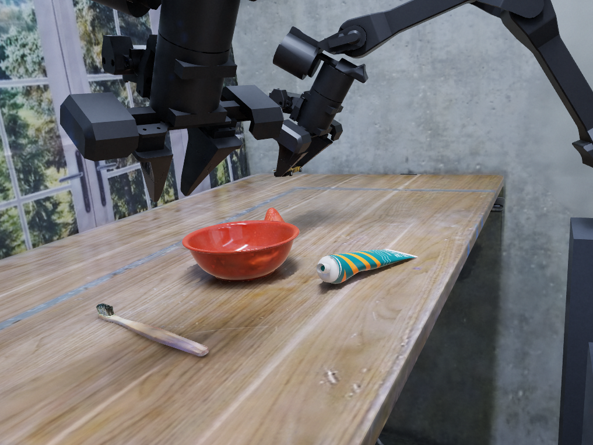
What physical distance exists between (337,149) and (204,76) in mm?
1179

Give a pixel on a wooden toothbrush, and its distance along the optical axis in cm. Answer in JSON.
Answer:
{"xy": [134, 326], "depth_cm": 59.5}

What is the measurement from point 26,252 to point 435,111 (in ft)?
3.379

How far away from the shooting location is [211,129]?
480mm

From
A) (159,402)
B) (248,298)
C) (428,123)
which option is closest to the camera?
(159,402)

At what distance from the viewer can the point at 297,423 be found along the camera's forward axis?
413 millimetres

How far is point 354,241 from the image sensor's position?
0.883 m

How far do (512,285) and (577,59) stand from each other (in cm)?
58.3

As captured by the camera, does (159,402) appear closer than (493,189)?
Yes

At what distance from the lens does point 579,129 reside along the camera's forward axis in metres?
0.839

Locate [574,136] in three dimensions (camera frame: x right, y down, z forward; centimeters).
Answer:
(66.8, -20.6, 129.3)

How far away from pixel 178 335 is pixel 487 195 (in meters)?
0.814

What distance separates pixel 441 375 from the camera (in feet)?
5.202

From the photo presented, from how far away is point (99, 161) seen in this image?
112.4 centimetres

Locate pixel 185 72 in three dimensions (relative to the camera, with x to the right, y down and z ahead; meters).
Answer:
(-0.083, -0.112, 0.403)

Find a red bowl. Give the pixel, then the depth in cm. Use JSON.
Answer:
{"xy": [258, 246], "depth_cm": 82.2}

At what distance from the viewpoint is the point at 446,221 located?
38.07 inches

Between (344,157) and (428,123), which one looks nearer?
(428,123)

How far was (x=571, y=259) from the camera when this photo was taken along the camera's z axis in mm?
854
